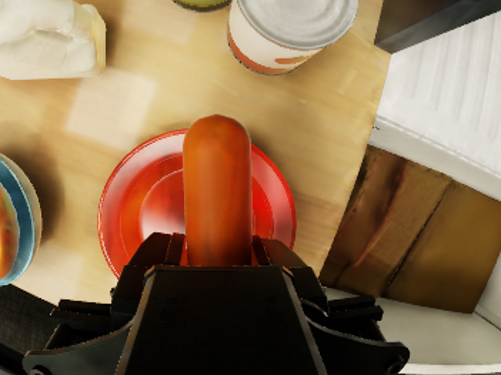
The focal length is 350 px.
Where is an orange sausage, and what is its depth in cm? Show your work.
Pixel: (221, 241)
Endpoints: (184, 191), (251, 189)
Size in the image = √((251 - 184)² + (191 - 189)²) = 67 px
Actual size ≈ 2.3 cm
Distance = focal length × actual size / size in the image = 350 × 2.3 / 67 = 12.0 cm
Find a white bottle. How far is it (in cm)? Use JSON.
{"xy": [16, 33], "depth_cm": 9.9}
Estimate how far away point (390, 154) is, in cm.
29.9
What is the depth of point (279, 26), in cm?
10.6
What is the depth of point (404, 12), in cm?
13.6
